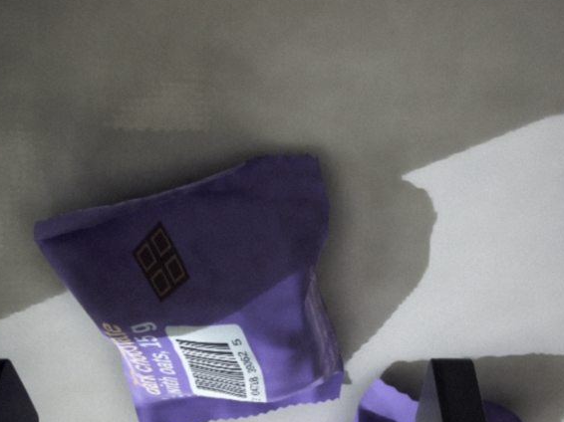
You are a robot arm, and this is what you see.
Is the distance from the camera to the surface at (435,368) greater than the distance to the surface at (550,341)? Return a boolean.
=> false
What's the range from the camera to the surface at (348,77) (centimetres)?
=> approximately 10.9 cm
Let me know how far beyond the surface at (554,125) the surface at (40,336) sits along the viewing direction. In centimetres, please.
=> approximately 3.4 cm
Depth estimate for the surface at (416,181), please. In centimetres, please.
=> approximately 12.5 cm
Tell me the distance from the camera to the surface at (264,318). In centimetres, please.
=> approximately 12.2 cm
